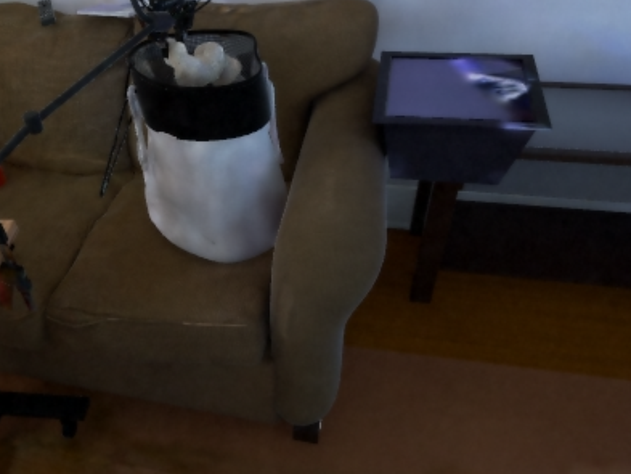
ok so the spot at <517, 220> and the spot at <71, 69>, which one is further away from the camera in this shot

the spot at <517, 220>

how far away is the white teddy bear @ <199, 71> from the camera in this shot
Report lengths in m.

1.3 meters

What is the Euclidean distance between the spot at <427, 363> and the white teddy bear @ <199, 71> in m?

1.1 meters

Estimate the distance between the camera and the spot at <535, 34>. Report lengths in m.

1.9 meters

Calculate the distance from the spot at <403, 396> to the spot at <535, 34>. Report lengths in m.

1.1 meters

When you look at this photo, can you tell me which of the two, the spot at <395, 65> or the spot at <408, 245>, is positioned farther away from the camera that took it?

the spot at <408, 245>

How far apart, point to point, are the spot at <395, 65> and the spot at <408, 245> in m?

0.8 meters

